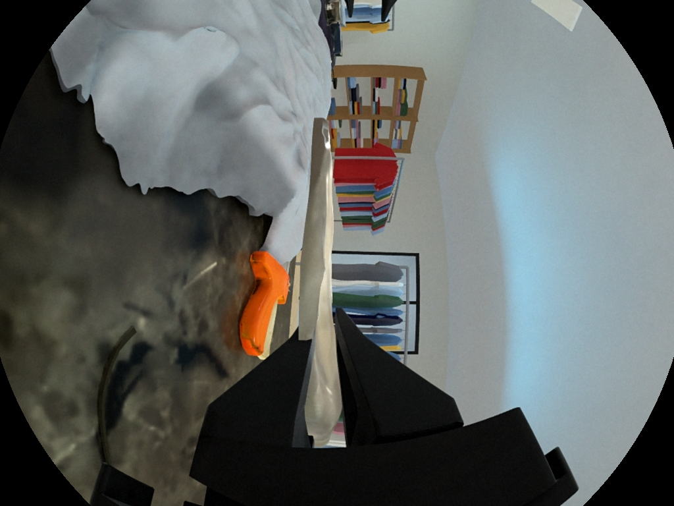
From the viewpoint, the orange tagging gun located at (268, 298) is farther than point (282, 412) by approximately 24.3 cm.
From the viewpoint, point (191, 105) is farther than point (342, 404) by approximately 4.8 cm.
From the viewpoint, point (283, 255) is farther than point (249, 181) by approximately 12.1 cm.
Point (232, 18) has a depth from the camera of 13.4 cm.
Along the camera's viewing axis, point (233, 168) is 20.7 cm out.
